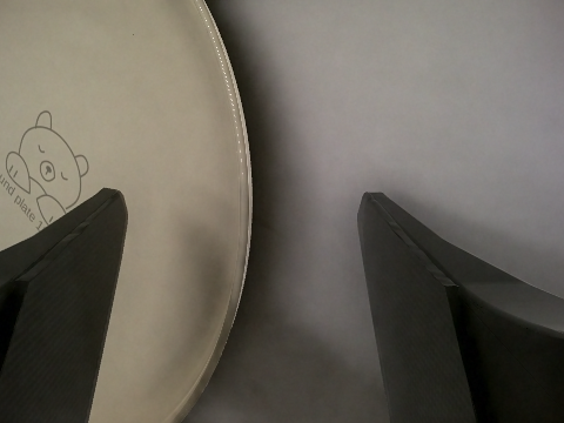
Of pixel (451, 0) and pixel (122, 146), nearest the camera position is pixel (451, 0).
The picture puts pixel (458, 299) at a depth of 9.0 cm.
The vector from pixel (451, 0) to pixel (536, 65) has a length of 2.5 cm.
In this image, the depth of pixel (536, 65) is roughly 13.8 cm.
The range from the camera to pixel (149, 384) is 19.3 cm.
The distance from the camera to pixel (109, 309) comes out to 13.9 cm.
